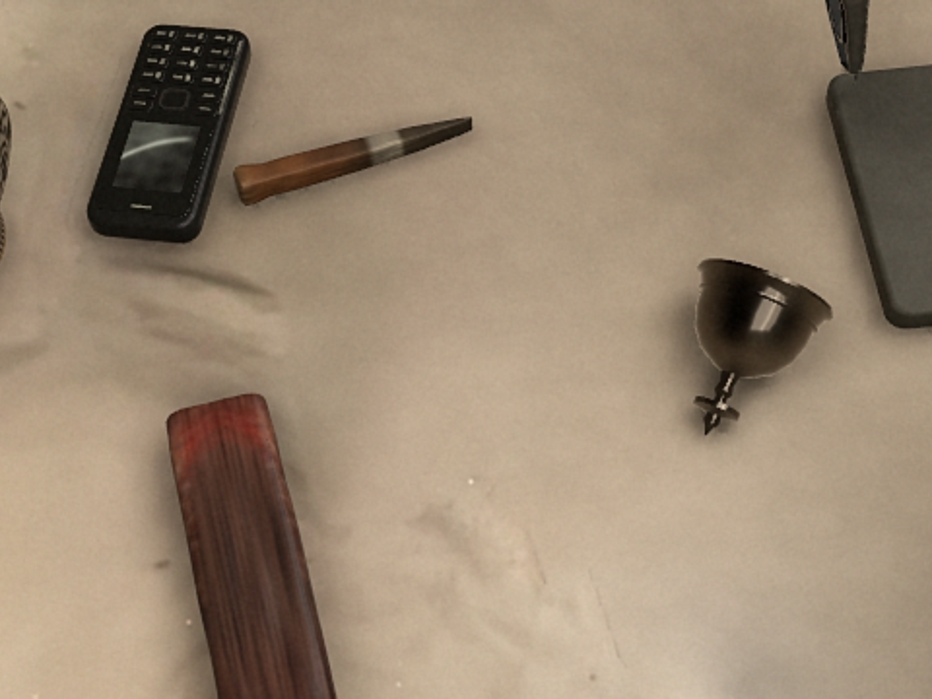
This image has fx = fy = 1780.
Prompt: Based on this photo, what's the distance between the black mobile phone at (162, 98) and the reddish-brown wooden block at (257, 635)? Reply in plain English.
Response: Looks like 26.7cm.

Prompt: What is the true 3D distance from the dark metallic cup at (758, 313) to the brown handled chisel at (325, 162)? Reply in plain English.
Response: Around 19.7cm.

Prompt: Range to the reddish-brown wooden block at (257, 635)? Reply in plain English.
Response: Depth: 61.1cm.

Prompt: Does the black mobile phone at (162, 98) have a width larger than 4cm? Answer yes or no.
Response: Yes

